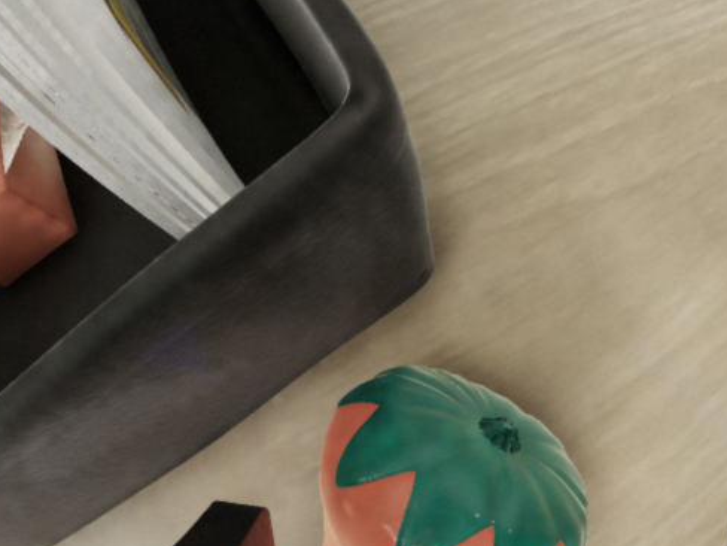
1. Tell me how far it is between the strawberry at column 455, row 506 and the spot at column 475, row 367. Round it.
~2 inches
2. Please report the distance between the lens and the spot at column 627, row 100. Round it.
~5 inches
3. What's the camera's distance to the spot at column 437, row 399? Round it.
~3 inches
